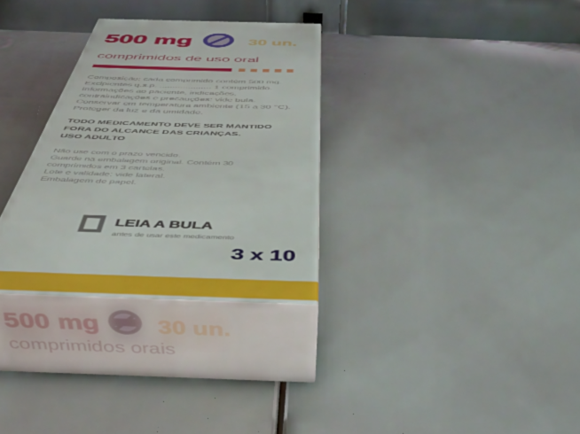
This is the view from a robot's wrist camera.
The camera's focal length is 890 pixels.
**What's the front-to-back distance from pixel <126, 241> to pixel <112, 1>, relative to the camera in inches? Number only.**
6.4

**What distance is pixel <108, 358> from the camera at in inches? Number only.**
7.2

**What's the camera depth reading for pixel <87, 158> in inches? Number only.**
8.4

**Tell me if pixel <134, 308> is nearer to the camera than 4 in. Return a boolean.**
False

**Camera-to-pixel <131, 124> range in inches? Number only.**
8.9

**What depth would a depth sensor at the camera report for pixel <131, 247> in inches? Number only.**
7.3

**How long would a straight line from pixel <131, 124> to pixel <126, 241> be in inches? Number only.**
1.9

